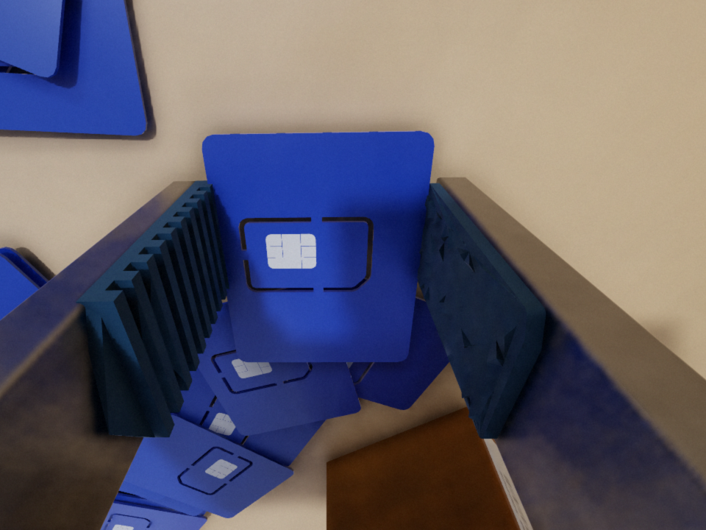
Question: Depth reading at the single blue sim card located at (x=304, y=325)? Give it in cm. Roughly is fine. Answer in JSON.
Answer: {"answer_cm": 8}

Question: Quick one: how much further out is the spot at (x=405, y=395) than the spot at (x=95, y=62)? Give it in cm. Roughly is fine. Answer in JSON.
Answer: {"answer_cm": 6}

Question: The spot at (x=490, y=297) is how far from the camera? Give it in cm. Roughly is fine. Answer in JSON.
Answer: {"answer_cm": 4}

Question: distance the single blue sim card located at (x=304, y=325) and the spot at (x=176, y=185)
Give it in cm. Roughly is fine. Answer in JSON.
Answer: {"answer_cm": 4}

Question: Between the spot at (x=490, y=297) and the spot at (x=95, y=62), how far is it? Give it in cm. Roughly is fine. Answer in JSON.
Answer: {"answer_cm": 8}

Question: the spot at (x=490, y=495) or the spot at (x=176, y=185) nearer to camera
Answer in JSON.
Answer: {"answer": "spot at (x=176, y=185)"}

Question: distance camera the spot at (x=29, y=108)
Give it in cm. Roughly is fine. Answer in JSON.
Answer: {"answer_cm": 6}

